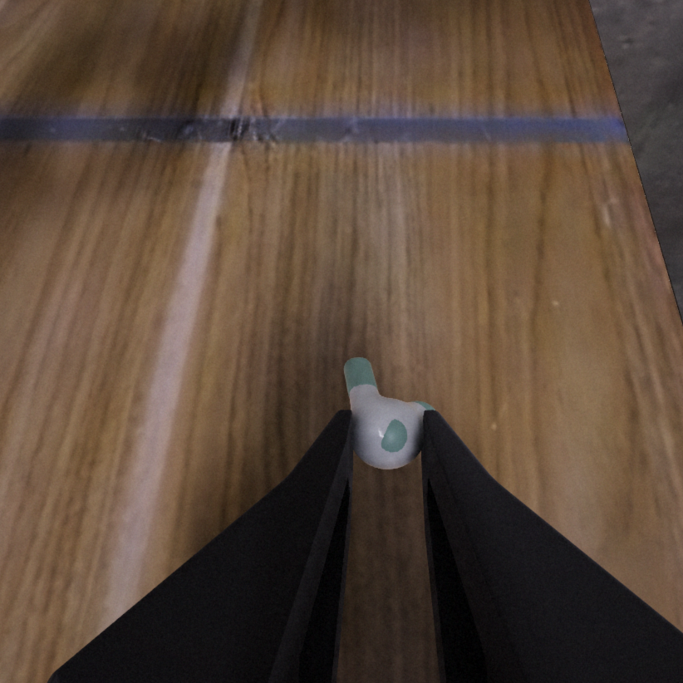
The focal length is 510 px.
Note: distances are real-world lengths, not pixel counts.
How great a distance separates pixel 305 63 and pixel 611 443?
0.869 ft

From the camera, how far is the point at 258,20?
0.323 meters

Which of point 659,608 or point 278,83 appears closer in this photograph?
point 659,608

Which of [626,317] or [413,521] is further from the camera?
[626,317]

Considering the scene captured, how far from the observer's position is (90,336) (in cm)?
22.7

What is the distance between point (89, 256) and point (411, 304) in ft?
0.509

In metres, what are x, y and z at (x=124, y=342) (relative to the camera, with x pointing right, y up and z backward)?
(-0.094, 0.000, -0.225)

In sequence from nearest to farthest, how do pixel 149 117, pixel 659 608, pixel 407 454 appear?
pixel 407 454
pixel 659 608
pixel 149 117

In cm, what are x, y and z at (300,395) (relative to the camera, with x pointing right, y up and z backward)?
(-1.7, -2.2, -21.0)

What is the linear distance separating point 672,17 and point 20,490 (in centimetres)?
57.3

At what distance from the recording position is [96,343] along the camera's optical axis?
225mm

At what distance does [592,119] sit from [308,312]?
0.633ft

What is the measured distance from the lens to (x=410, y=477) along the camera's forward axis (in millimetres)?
194

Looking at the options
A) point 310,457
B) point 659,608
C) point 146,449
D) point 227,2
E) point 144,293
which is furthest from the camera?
point 227,2

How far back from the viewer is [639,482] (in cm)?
18.9

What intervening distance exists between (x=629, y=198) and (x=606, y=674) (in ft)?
0.843

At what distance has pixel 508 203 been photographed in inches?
9.82

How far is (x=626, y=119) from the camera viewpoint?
20.30 inches

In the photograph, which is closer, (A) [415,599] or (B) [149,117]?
(A) [415,599]

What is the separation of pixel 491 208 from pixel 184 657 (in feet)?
0.786

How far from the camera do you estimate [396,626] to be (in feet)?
0.568

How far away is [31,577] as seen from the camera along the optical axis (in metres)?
0.185

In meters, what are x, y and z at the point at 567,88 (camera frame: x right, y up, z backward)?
(0.130, 0.145, -0.284)
